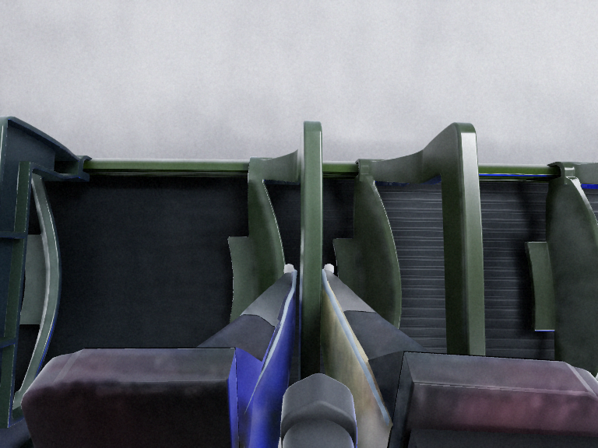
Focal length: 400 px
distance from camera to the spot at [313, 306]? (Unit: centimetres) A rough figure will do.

About 11 cm.

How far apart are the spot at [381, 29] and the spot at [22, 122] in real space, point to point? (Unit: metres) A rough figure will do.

About 0.18 m apart.

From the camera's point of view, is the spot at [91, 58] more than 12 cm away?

Yes.

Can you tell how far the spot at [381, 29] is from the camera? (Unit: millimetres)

225 mm from the camera.

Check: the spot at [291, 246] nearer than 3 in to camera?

No.

